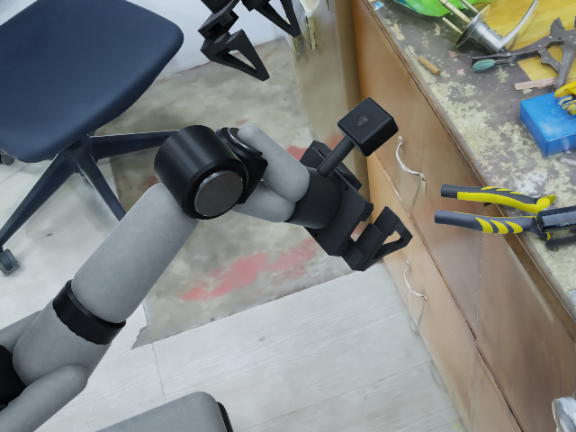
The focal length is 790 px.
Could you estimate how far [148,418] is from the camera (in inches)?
61.83

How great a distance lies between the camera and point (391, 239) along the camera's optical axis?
5.616 feet

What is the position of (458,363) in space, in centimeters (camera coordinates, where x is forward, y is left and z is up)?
(147.3, -31.7, -27.3)

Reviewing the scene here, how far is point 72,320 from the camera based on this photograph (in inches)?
26.56

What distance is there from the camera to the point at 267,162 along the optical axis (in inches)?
28.11

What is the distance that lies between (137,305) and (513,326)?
577mm

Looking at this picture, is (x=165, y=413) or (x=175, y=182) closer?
(x=175, y=182)

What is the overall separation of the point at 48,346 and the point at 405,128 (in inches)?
31.01

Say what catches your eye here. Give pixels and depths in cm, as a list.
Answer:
- chrome door handle (499, 45): 111.0 cm
- locking pliers (560, 31): 112.2 cm

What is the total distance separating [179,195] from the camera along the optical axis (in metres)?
0.65

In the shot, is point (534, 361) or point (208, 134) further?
point (534, 361)

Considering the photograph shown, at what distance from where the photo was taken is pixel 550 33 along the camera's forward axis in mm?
1123

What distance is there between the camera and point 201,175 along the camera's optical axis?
2.084 ft

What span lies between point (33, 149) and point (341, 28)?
0.69m

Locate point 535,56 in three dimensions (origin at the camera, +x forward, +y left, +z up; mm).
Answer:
(1114, -348, 224)

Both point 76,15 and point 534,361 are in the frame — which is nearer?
point 534,361

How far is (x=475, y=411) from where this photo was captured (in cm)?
145.1

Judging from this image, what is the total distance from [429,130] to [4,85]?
1066 mm
